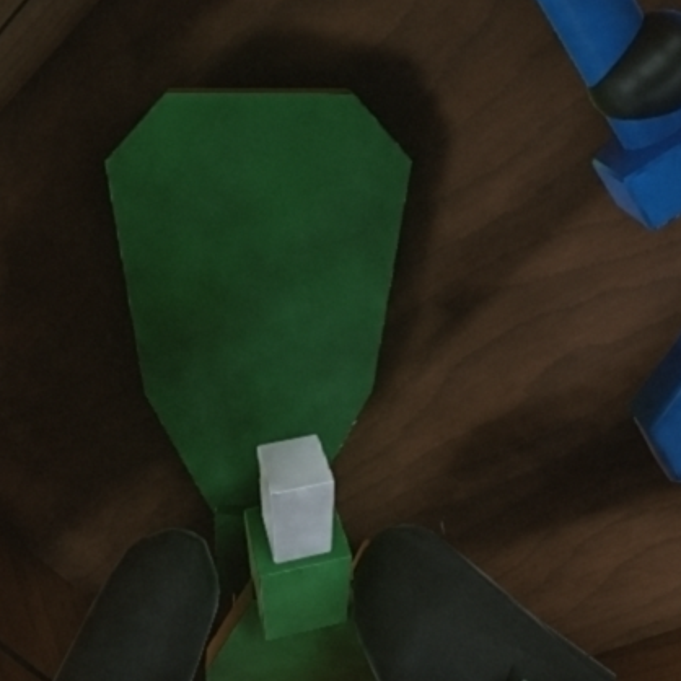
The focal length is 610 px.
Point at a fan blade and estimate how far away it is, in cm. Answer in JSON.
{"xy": [256, 303], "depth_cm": 8.4}
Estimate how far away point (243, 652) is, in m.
0.105
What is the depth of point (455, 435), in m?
0.099
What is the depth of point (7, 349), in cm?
10.3
